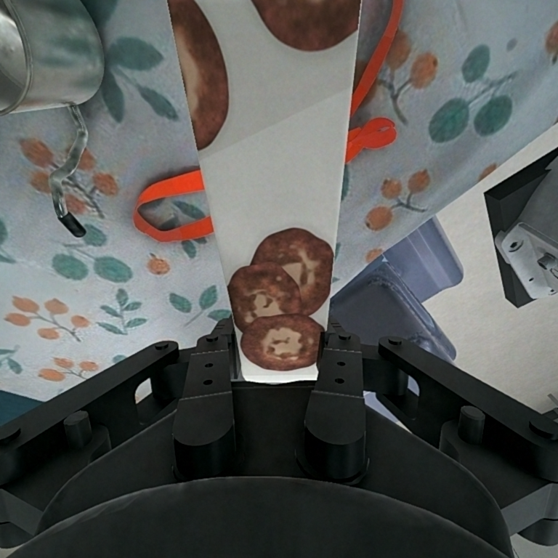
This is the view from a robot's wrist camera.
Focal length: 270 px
What depth does the camera see the orange lanyard seen at 192,179 at? (in millimeters)
231 millimeters

Can you tell how far point 163,86 is from the camera? (in millimeters)
196 millimeters

I'd like the distance from the camera to point 264,363. (in millimeters)
133 millimeters

Range to point 235,128? (in millimeters)
69 millimeters

How far away from the viewer does point 82,304 sit? (in millimeters)
301 millimeters

